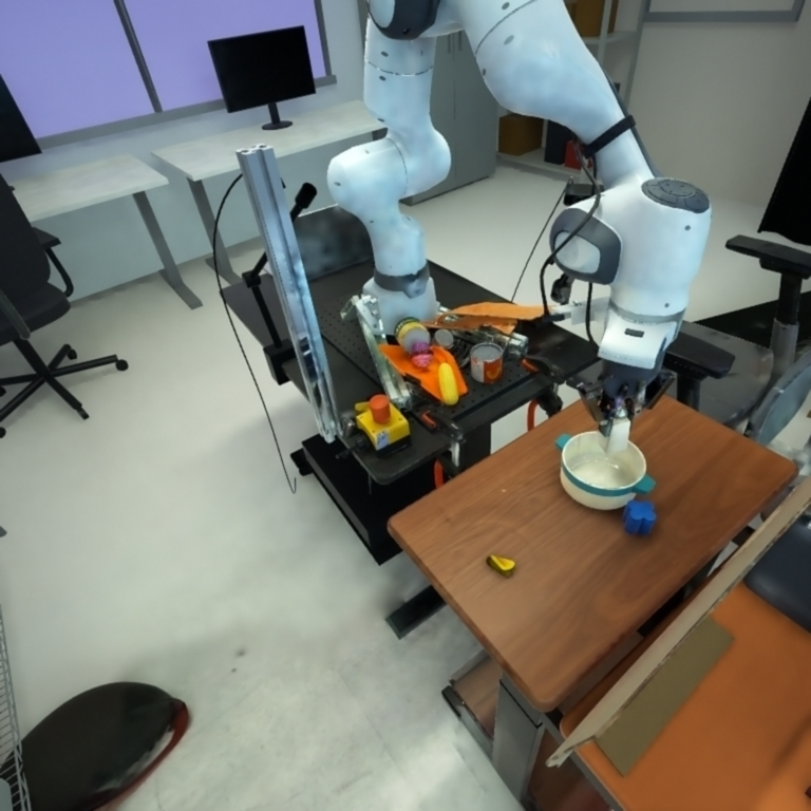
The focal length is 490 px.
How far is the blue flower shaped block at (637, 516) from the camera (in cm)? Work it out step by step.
Physical span ~ 4.7 cm
Edge pixels: (623, 516), (655, 518)
Apparent span = sqrt((655 - 623)**2 + (518 - 516)**2) = 32 px
Depth = focal length * physical span / apparent span = 490 * 4.7 / 32 = 72.0 cm
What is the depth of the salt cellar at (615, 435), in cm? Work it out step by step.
Physical span ~ 6.2 cm
Edge pixels: (603, 449), (630, 420)
Apparent span = sqrt((630 - 603)**2 + (449 - 420)**2) = 40 px
Depth = focal length * physical span / apparent span = 490 * 6.2 / 40 = 76.0 cm
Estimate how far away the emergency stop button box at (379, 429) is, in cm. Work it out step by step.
Physical span ~ 9.0 cm
Edge pixels: (369, 409), (390, 451)
Apparent span = sqrt((390 - 369)**2 + (451 - 409)**2) = 47 px
Depth = focal length * physical span / apparent span = 490 * 9.0 / 47 = 93.8 cm
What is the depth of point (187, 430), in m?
2.145
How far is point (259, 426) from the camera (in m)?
2.125
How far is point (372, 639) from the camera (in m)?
1.407
